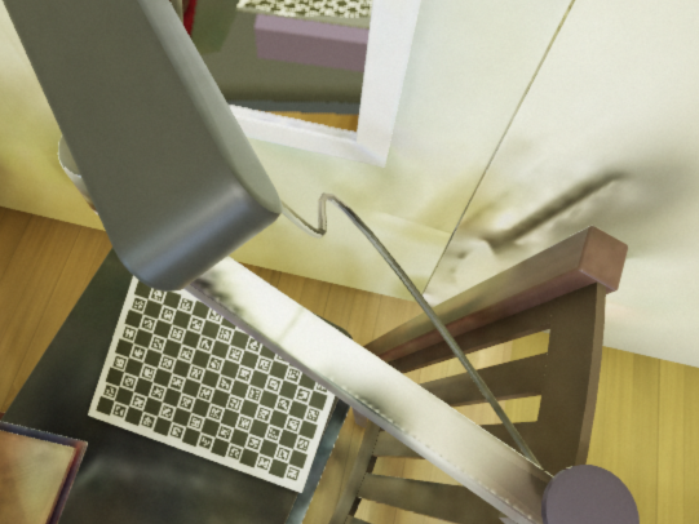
Q: how about the surface at (330, 343), is it farther than 20 inches from the camera
A: No
Q: Estimate the camera's range to the surface at (220, 341). Tell me briefly.
A: It's about 29.7 inches away.
Q: camera-to-surface at (101, 405) minus camera-to-surface at (348, 36)? Tell me briefly.
A: Depth difference is 5.9 inches.
Q: I'd like the distance from the camera to the surface at (448, 261). Tell me briefly.
A: Estimated at 43.4 inches.
Q: Now find how far the surface at (330, 177) is from the surface at (101, 405). Tell me briefly.
A: Estimated: 17.5 inches.
